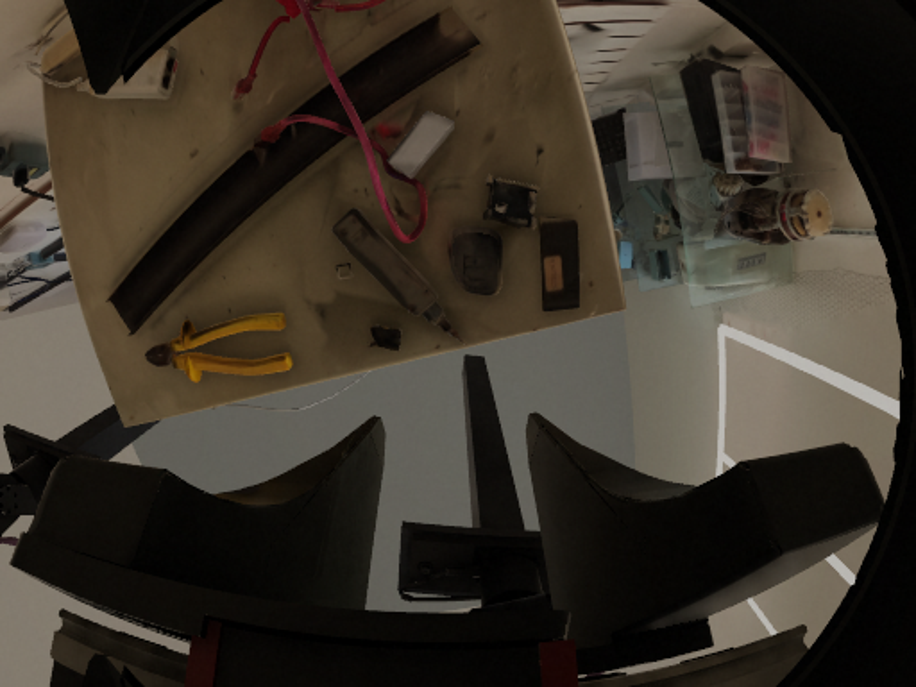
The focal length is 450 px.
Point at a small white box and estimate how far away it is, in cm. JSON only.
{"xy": [423, 131], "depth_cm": 31.8}
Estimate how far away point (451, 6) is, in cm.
30.0
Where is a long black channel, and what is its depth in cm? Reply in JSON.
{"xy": [165, 258], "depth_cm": 35.7}
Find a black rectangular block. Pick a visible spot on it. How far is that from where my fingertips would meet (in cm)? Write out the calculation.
Where the fingertips would meet: pixel (453, 411), depth ≈ 14.6 cm
Black rectangular block: pixel (553, 269), depth ≈ 36.5 cm
Forward = object depth - fingertip depth = 36.5 - 14.6 = 21.9 cm
Right of the fingertips ≈ 8.2 cm
Down from the fingertips ≈ -8.5 cm
Total distance = √(forward² + right² + down²) = √(21.9² + 8.2² + (-8.5)²) = 24.9 cm
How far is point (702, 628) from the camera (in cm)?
6.4
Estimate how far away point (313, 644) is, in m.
0.028
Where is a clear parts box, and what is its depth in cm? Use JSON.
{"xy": [755, 90], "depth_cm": 68.4}
